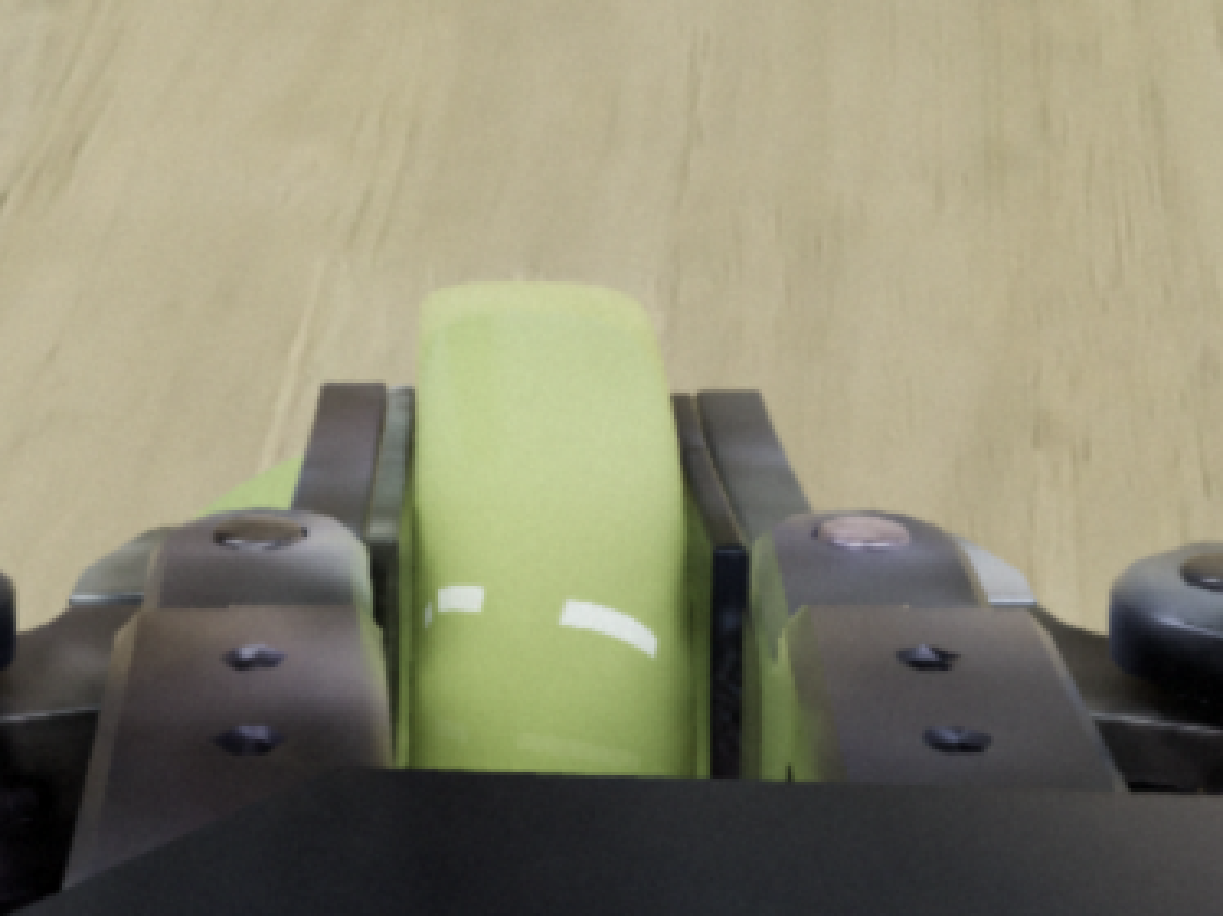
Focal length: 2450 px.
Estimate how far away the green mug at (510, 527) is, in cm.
15.2
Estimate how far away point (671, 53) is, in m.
0.383
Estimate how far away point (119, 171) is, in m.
0.370
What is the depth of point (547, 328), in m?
0.169
